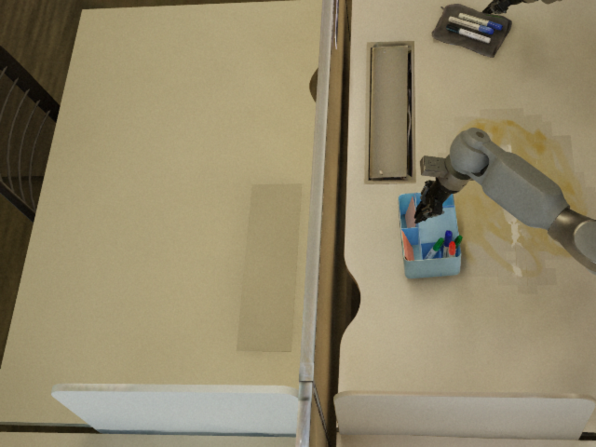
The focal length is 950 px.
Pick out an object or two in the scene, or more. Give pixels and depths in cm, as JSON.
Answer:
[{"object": "grey cleaning cloth", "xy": [496, 39], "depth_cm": 277.2}, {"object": "cable hatch lid", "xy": [393, 158], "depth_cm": 260.9}]

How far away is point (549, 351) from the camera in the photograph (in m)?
2.278

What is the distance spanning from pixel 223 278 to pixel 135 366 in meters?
0.320

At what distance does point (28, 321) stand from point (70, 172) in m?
0.471

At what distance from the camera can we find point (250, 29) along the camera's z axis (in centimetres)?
293.3

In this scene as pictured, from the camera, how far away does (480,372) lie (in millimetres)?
2271

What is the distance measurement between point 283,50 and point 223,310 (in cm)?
87.3

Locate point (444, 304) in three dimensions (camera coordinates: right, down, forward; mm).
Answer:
(368, 202, 2374)

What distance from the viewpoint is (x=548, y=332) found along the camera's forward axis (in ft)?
7.554

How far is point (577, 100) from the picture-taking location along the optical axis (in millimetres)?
2639

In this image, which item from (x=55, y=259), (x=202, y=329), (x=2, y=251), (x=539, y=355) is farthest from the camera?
(x=2, y=251)

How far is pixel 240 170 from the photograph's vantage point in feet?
8.752

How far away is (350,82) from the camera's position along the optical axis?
2.766m

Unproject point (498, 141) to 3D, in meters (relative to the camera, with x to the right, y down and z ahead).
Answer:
(0.551, -0.226, 2.601)

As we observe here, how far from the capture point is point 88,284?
99.96 inches

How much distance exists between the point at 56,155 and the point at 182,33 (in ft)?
1.832

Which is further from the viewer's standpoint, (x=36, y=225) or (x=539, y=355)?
(x=36, y=225)

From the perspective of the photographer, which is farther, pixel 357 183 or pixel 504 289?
pixel 357 183
